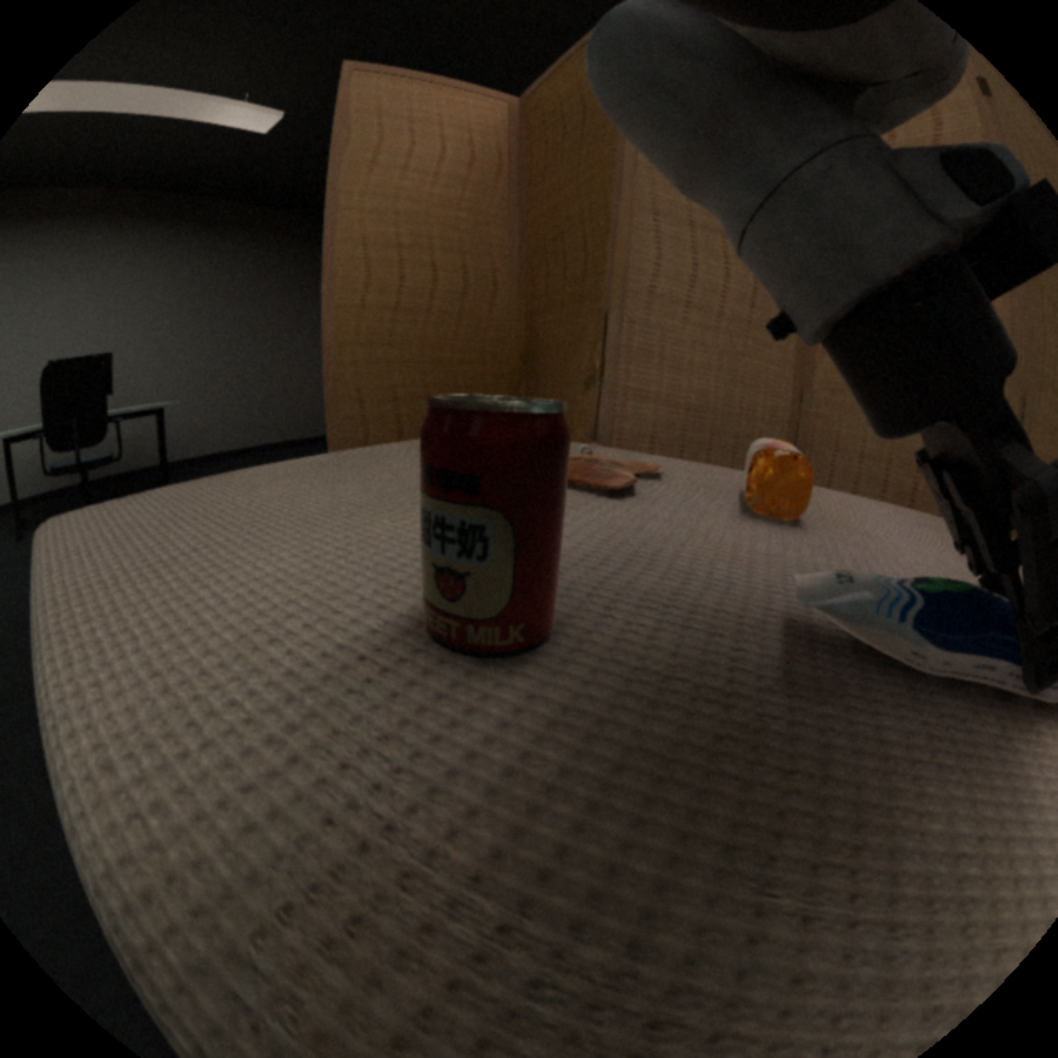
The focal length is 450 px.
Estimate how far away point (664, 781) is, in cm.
10.3
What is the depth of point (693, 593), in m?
0.22
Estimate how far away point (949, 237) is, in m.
0.08
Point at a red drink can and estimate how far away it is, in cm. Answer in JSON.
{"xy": [513, 580], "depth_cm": 14.6}
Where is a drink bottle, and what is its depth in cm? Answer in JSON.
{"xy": [776, 492], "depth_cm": 35.6}
